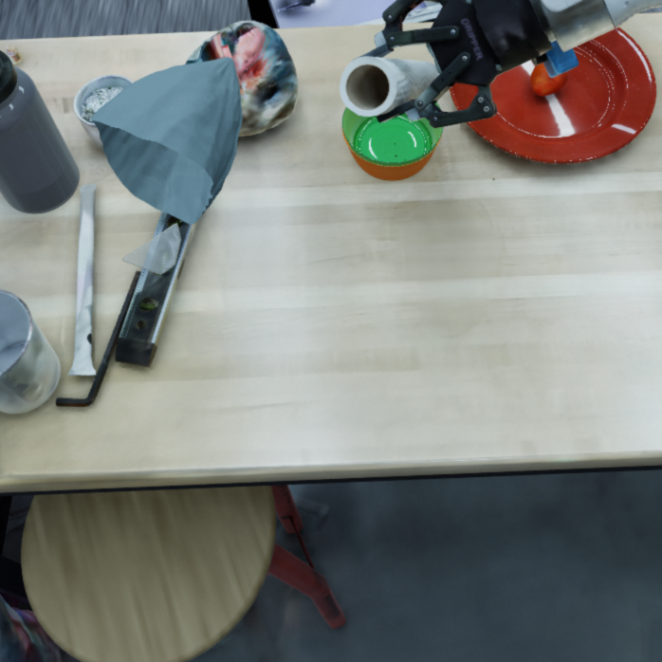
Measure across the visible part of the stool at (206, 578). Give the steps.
Physical size ≈ 44.5 cm
Opposite edges: (24, 586), (322, 574)
Size in pixels = sqrt((322 - 24)^2 + (586 - 574)^2) = 298 px
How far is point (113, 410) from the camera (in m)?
0.877
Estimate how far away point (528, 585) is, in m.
1.668
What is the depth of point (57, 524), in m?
1.122
